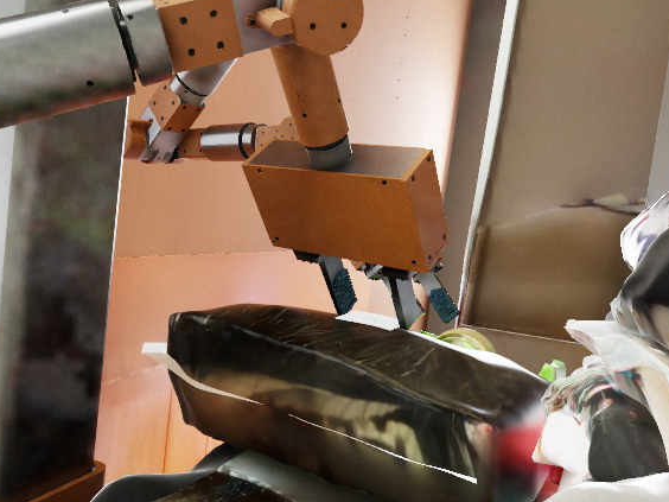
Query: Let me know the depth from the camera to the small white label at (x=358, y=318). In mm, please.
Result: about 619 millimetres
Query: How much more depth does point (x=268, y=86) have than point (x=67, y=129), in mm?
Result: about 1129 millimetres
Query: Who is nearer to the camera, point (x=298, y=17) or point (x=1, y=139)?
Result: point (x=298, y=17)
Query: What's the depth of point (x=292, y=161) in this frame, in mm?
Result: about 538 millimetres
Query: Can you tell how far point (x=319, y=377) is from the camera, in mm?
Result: about 557 millimetres
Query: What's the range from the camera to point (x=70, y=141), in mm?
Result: about 551 millimetres
